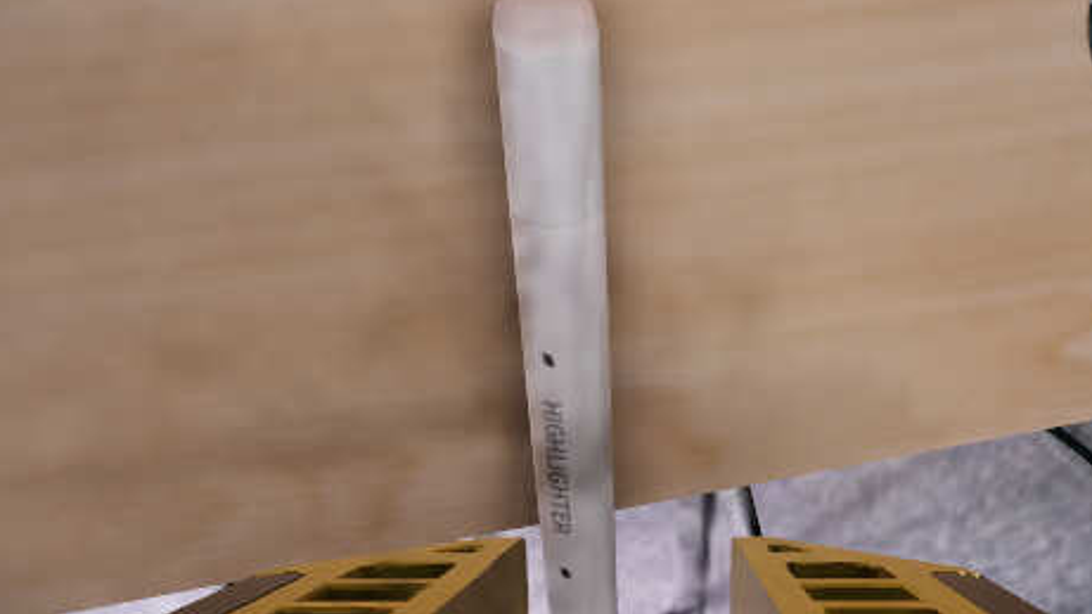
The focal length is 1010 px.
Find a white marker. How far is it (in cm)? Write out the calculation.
Pixel: (574, 420)
Endpoints: (530, 421), (610, 419)
Span in pixels = √((610 - 530)² + (421 - 419)²) = 80 px
Real span ≈ 1.2 cm
Distance = focal length · real span / span in pixels = 1010 · 1.2 / 80 = 15.2 cm
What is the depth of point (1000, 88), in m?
0.144
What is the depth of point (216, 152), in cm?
12.8
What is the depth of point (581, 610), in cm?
17.2
